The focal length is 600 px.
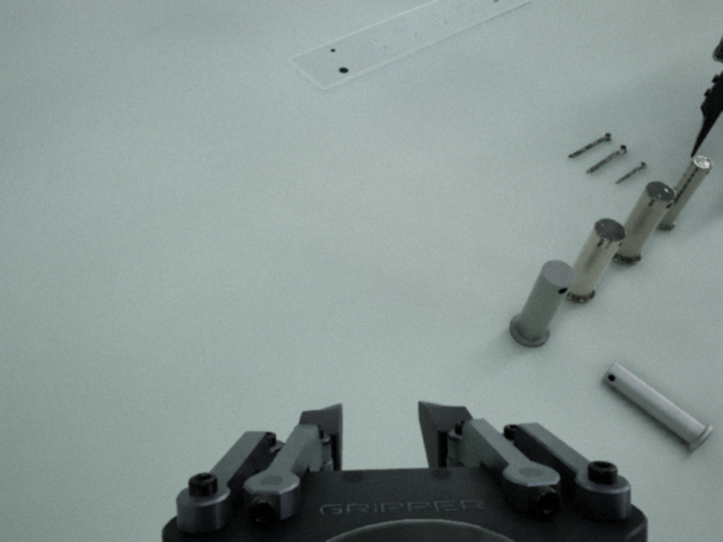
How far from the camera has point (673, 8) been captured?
0.672m

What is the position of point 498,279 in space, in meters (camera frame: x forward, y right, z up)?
(0.424, 0.097, -0.006)

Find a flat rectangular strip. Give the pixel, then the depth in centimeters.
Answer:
(427,18), 62.6 centimeters

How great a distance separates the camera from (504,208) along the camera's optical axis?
0.468 m

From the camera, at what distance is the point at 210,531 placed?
0.362 ft

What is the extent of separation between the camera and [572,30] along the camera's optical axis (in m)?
0.633

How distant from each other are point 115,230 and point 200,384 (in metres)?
0.146

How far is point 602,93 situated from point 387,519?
0.549 meters

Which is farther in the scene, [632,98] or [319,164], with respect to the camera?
[632,98]

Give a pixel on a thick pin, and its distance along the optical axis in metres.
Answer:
(526, 335), 0.387 metres

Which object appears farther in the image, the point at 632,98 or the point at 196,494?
the point at 632,98

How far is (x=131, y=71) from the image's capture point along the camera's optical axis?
0.551 metres

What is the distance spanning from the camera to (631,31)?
0.638m

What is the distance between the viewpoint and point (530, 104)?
1.806 feet

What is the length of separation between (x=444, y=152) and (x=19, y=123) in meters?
0.358

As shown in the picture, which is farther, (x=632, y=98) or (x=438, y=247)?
(x=632, y=98)

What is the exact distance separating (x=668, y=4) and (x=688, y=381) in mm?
497

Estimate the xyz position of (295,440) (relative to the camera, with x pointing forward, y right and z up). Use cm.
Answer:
(14.2, -1.6, -4.0)

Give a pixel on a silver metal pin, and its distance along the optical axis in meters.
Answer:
(643,221), 0.405 meters

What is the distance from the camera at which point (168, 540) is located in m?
0.109
